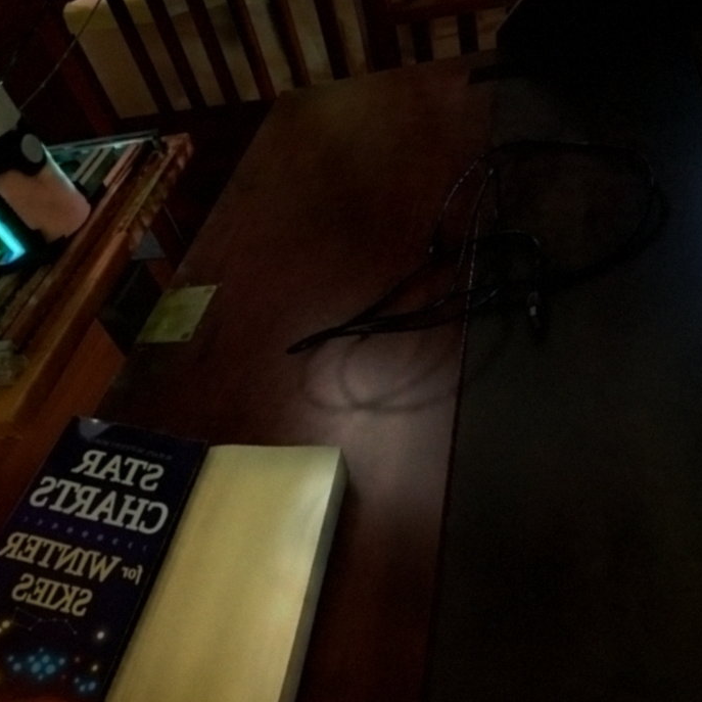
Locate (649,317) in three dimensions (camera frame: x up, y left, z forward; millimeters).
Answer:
(25, -224, 469)

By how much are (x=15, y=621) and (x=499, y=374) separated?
355 millimetres

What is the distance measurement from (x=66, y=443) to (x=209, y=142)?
1727 mm

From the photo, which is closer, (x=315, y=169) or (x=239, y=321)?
(x=239, y=321)

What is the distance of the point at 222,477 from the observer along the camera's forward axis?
0.431m

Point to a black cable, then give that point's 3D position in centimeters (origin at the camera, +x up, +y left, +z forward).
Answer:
(534,300), at (3.9, -14.3, 48.4)

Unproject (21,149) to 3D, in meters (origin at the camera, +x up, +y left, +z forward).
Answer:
(0.244, 0.399, 0.753)

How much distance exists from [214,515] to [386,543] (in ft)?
0.377

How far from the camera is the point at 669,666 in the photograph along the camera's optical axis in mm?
314

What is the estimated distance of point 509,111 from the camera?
72.5cm

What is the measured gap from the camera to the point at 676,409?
411mm

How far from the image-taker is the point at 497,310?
1.681 ft

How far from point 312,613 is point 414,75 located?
2.422 feet

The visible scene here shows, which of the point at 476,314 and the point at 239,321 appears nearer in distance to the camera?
the point at 476,314

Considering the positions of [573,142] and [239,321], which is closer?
[239,321]

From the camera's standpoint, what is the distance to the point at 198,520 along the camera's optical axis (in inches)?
16.21

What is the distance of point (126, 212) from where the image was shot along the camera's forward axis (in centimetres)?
91.3

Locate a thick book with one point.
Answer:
[183,681]

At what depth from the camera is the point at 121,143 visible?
3.282ft
